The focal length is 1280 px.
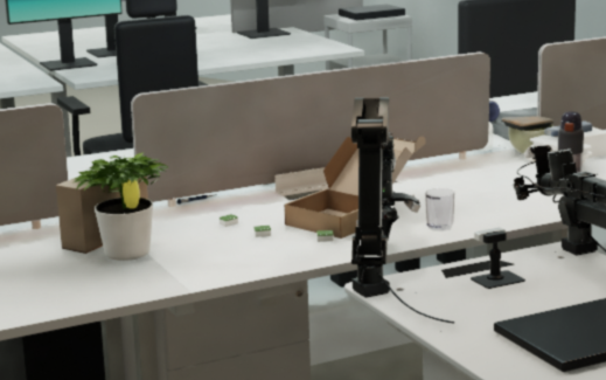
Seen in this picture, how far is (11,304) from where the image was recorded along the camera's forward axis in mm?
3060

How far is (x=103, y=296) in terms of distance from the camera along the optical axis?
10.139 feet

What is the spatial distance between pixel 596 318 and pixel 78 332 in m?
1.738

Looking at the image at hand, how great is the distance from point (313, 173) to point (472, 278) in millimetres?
934

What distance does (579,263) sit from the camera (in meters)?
3.192

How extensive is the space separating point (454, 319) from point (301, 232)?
75.2cm

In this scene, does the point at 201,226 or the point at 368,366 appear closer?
the point at 201,226

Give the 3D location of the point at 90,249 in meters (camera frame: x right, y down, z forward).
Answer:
(-0.559, 0.157, 3.401)

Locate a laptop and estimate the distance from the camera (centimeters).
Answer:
(573, 331), 270.4 centimeters

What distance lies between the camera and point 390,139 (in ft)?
10.736

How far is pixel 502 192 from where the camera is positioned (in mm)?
3800

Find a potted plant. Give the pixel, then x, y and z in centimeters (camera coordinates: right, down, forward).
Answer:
(122, 228), at (-46.0, 9.8, 328.0)

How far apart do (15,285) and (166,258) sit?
0.387m

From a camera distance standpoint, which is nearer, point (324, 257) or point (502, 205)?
point (324, 257)

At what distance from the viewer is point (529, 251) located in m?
3.295

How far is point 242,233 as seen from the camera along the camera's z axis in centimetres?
351.2

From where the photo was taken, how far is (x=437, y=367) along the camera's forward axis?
3.010 m

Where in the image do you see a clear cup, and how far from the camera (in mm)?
[445, 198], 3431 mm

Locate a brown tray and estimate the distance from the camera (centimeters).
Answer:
[515,124], 415.5 centimeters

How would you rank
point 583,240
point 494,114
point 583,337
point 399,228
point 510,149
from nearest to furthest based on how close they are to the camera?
1. point 583,337
2. point 583,240
3. point 399,228
4. point 510,149
5. point 494,114

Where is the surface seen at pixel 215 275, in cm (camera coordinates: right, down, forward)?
(-21.8, 21.2, 320.3)
